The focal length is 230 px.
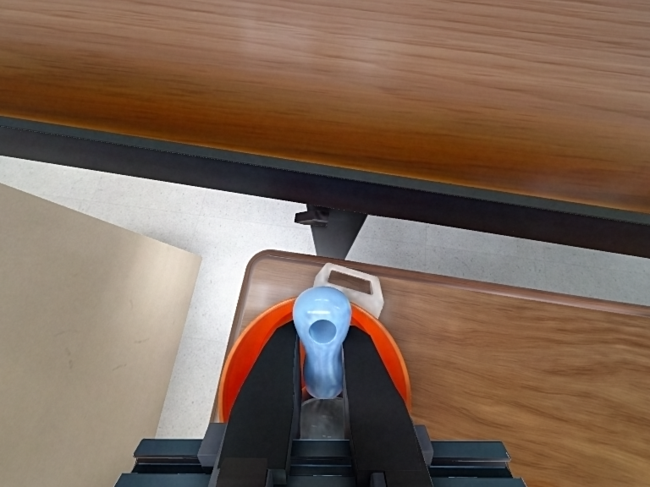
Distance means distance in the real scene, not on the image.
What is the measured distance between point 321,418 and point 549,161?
0.14 m

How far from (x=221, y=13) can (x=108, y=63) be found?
0.04m

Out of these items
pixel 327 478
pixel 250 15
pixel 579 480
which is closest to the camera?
pixel 327 478

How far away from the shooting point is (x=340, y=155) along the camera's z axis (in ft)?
0.21

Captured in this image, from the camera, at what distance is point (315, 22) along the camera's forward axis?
0.08 metres

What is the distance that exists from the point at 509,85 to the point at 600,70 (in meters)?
0.03

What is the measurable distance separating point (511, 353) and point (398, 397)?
12.4 cm

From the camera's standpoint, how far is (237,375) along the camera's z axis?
0.11m

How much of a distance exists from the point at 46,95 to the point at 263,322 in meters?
0.11

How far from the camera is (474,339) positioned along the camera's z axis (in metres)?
0.14

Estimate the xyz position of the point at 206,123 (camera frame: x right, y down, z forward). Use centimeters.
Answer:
(-3.5, -3.6, 6.7)

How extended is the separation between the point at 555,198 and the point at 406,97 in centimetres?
5.0

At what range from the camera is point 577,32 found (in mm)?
75

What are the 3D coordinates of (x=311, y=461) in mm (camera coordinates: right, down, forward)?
(-3, 58, 60)

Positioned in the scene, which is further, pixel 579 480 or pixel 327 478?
pixel 579 480

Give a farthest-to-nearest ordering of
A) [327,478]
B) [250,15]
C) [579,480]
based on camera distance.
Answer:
[579,480] > [250,15] > [327,478]

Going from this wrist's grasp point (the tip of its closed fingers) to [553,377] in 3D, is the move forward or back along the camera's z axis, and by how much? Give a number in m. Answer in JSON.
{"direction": "forward", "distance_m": 0.040}

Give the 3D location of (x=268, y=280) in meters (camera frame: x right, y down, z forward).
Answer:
(-0.037, 0.024, 0.151)

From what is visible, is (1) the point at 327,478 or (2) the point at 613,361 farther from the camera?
(2) the point at 613,361

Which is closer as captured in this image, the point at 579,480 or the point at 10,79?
the point at 10,79

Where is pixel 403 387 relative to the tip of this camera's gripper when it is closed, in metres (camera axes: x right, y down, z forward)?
(0.037, 0.023, 0.005)

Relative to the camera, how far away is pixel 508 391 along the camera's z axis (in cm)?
13.6

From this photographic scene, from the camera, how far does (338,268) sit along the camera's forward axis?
0.371ft

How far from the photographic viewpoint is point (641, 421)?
13.2cm

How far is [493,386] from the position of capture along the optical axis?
0.14 meters

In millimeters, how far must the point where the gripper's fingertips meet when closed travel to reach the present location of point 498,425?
124

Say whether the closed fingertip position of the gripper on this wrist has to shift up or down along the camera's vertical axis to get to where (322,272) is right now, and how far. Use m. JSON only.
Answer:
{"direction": "up", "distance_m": 0.028}
